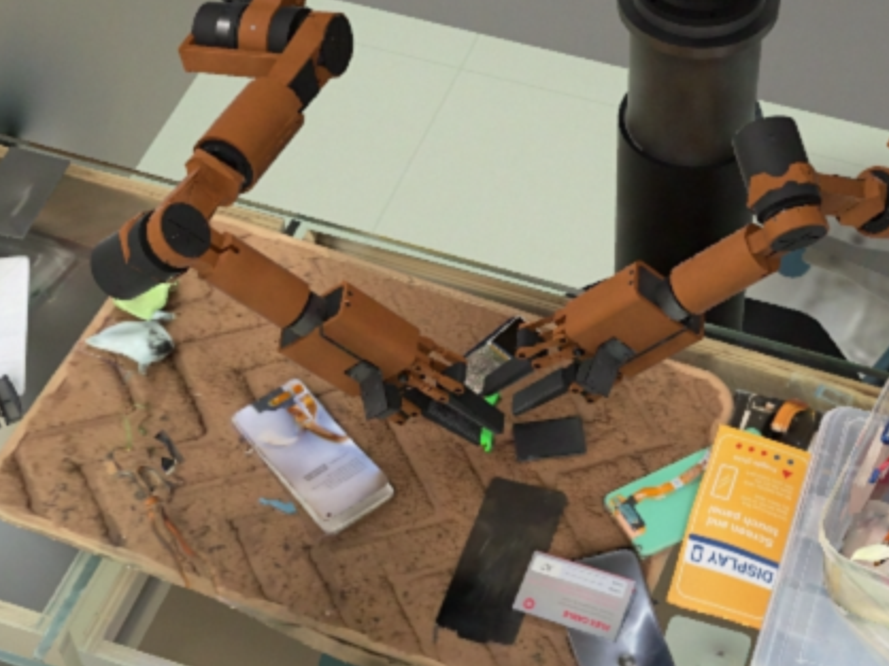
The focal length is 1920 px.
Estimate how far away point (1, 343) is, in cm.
189.3
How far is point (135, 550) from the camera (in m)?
1.737
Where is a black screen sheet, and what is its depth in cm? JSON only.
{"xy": [488, 573], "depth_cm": 172.2}
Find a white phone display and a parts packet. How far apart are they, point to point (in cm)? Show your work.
White phone display: pixel (322, 488), depth ≈ 176.6 cm
Parts packet: pixel (585, 611), depth ≈ 168.5 cm
Offset in the image plane ≈ 26.2 cm
Depth offset = 176.6 − 168.5 = 8.1 cm
Total distance = √(offset in the image plane² + depth offset²) = √(26.2² + 8.1²) = 27.4 cm
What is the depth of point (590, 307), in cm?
158.4
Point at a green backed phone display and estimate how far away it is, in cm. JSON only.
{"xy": [664, 518], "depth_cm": 175.6}
